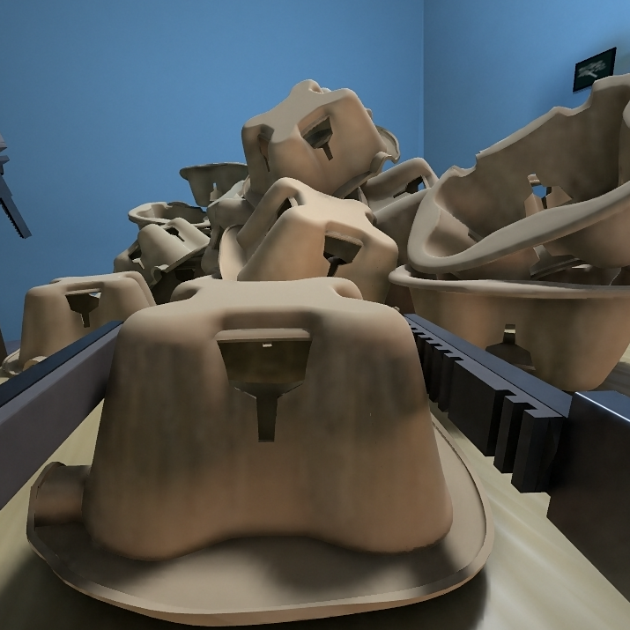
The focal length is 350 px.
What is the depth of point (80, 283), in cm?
22.2
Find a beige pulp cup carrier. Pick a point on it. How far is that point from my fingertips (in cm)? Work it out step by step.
Where the fingertips would meet: pixel (265, 339), depth: about 9.9 cm
Beige pulp cup carrier: pixel (358, 156), depth: about 22.6 cm
Ahead = object depth - fingertip depth = 22.6 - 9.9 = 12.7 cm
Right of the fingertips: about 5.7 cm
Down from the fingertips: about -11.0 cm
Distance = sqrt(ahead^2 + right^2 + down^2) = sqrt(12.7^2 + 5.7^2 + (-11.0)^2) = 17.7 cm
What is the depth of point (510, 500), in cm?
9.1
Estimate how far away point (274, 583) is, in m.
0.06
